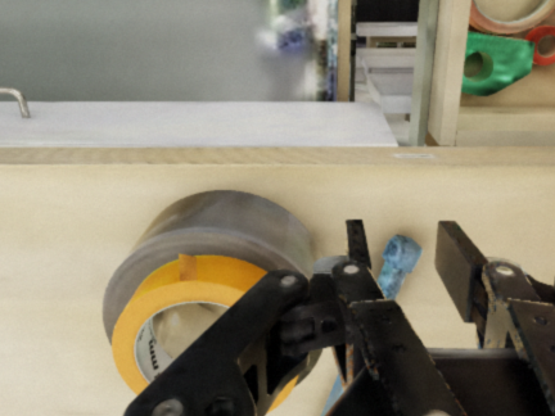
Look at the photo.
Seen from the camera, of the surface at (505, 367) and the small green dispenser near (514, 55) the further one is the small green dispenser near (514, 55).
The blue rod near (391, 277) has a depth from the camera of 10 in.
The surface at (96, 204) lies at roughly 11 in from the camera.
